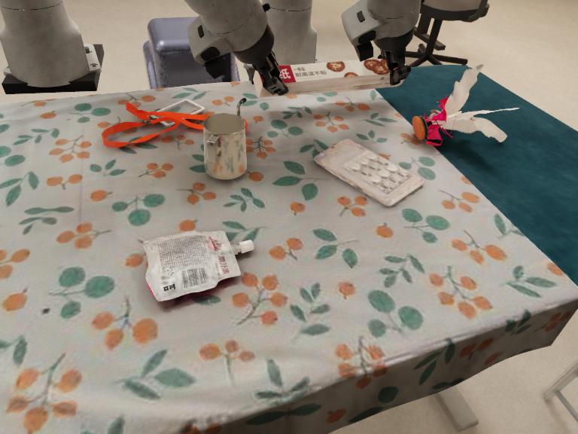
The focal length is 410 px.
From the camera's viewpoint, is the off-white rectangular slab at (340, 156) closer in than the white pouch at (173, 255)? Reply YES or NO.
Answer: NO
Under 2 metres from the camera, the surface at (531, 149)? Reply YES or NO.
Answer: YES
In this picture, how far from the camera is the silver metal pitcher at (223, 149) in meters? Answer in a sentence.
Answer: The camera is separated from the silver metal pitcher at (223, 149) by 0.63 metres.
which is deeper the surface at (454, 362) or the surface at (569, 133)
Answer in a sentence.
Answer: Looking at the surface at (454, 362) and the surface at (569, 133), the one further back is the surface at (569, 133).
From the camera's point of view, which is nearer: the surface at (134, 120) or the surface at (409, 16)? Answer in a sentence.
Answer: Comparing the surface at (134, 120) with the surface at (409, 16), the nearer to the camera is the surface at (409, 16).
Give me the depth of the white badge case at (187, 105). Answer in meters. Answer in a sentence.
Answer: The distance between the lens and the white badge case at (187, 105) is 0.83 metres.
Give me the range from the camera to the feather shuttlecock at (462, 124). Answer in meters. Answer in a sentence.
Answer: The feather shuttlecock at (462, 124) has a depth from the camera of 0.81 metres.
